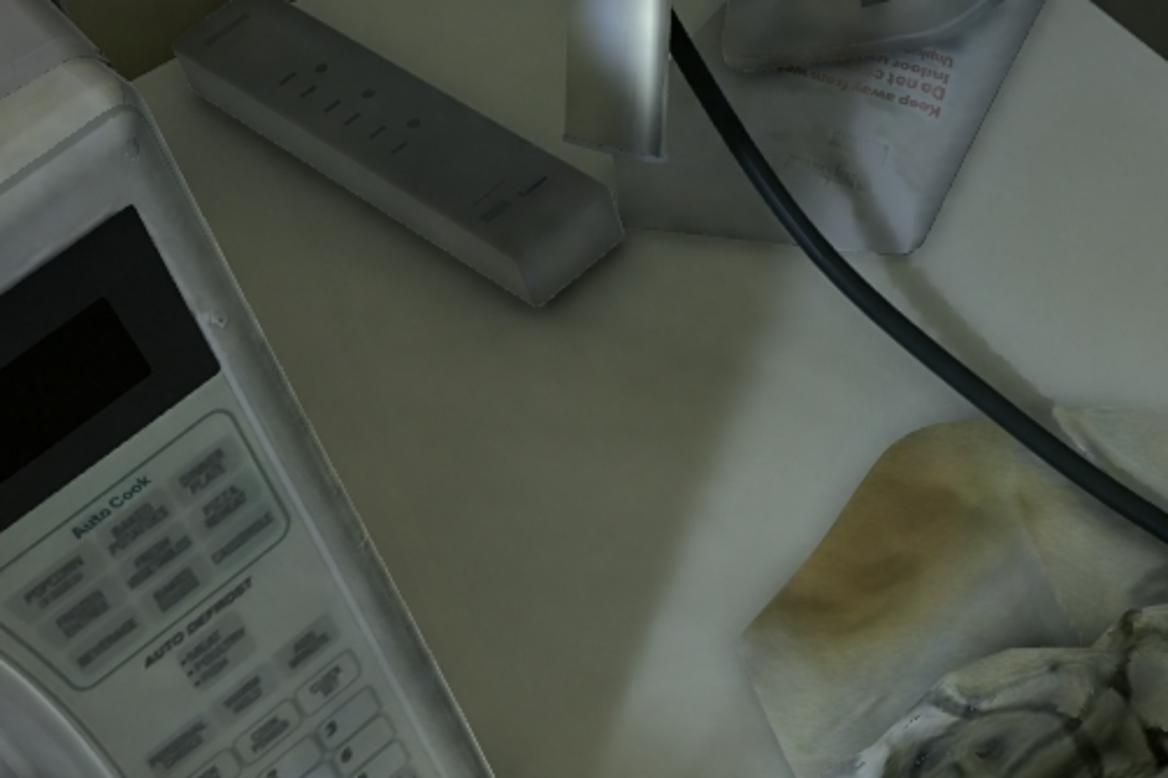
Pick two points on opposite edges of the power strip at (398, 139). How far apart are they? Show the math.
True span ≈ 5.0 cm
Edge pixels: (362, 197), (432, 86)
Span in pixels = √((432 - 362)² + (197 - 86)²) = 131 px
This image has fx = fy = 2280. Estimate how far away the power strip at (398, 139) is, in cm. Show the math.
Depth = focal length · true span / span in pixels = 2280 · 5.0 / 131 = 87.0 cm
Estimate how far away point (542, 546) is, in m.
0.76
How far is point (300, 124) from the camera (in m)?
0.87
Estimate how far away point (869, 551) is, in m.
0.73
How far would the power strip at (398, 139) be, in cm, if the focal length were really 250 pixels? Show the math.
Depth = focal length · true span / span in pixels = 250 · 5.0 / 131 = 9.5 cm
